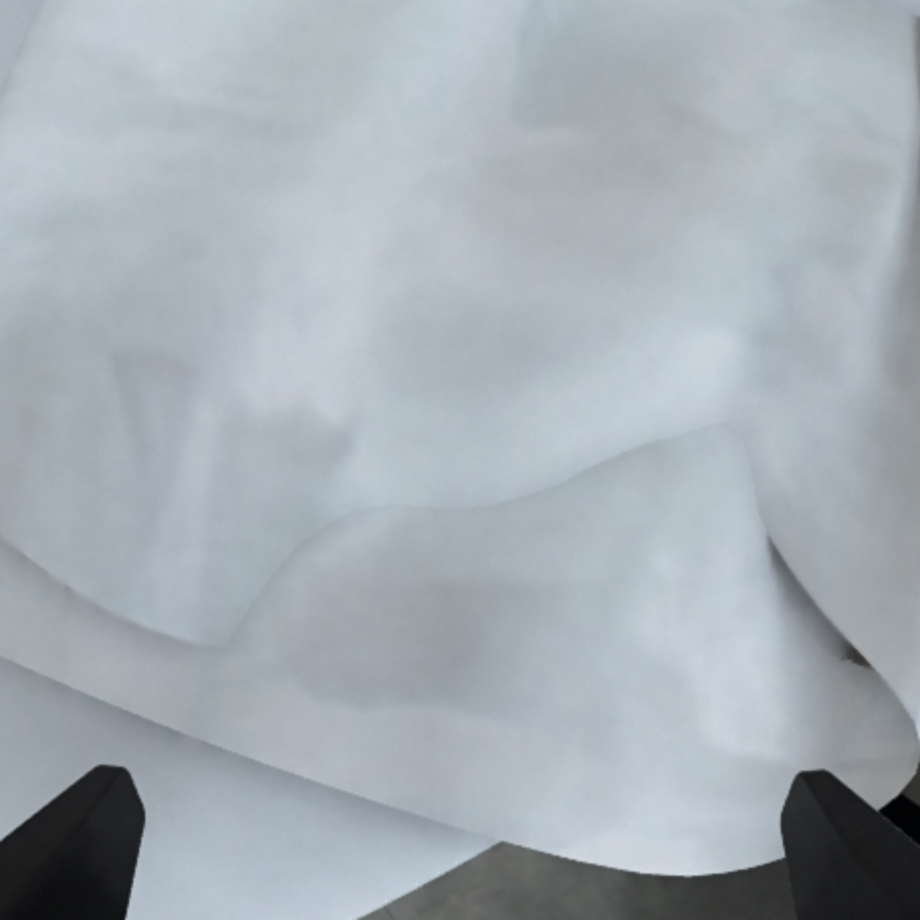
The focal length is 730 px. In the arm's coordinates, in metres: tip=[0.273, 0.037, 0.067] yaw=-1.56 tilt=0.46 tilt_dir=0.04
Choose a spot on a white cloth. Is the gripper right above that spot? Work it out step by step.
White cloth: pixel (590, 333)
Where the gripper would land: (474, 696)
Gap right in the image ≈ 0.024 m
Gap up in the image ≈ 0.075 m
Image right, in the arm's axes = (cos(yaw), sin(yaw)) = (cos(-1.56), sin(-1.56)) = (0.011, -1.000)
Image up, in the arm's axes = (-sin(yaw), cos(yaw)) = (1.000, 0.011)
Move = gap right × image right + gap up × image up = 0.024 × (0.011, -1.000) + 0.075 × (1.000, 0.011) = (0.075, -0.023) m
Target = tip + move = (0.273, 0.037) + (0.075, -0.023) = (0.348, 0.014) m
Distance to move = √(0.075² + (-0.023)²) = 0.078 m
Lined up (within 0.02 m)? 0.078 ≥ 0.02, so no
